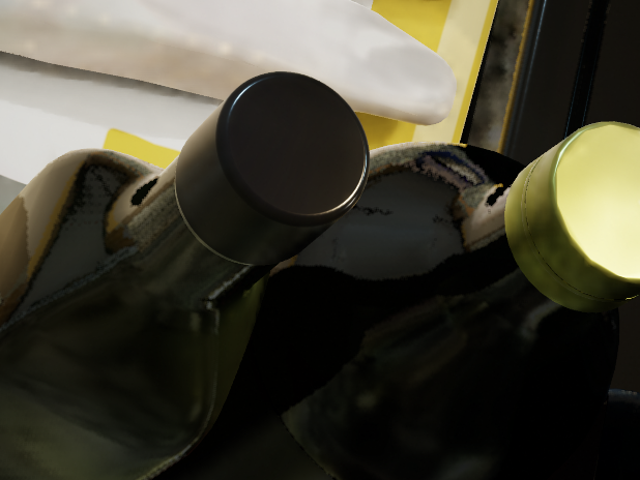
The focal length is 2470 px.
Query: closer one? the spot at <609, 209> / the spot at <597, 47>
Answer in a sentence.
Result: Weighing the spot at <609, 209> against the spot at <597, 47> for camera distance, the nearer is the spot at <609, 209>.
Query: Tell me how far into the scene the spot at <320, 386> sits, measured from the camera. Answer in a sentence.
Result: From the lens, the spot at <320, 386> is about 54.0cm away.
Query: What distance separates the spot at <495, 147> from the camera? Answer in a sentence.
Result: The camera sees the spot at <495, 147> at a depth of 73.2cm.
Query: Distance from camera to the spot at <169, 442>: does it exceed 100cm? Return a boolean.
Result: False
